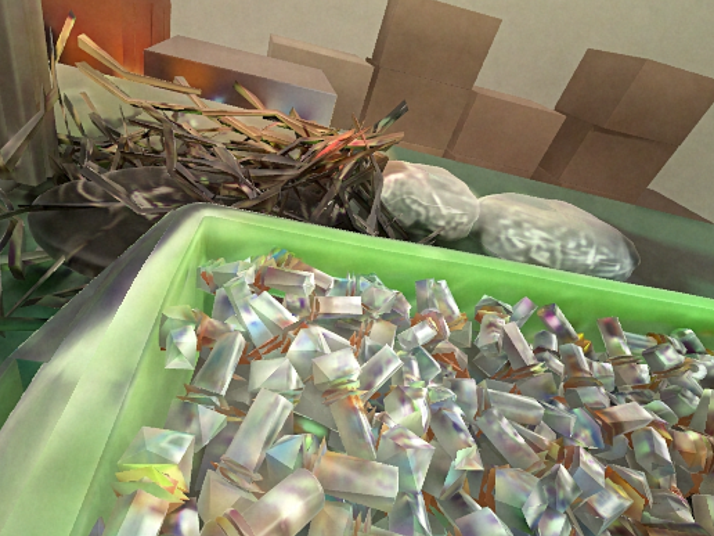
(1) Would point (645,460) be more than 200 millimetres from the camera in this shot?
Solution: No.
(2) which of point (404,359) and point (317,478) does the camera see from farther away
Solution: Point (404,359).
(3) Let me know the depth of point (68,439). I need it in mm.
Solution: About 68 millimetres.
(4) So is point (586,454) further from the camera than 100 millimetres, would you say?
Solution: Yes.
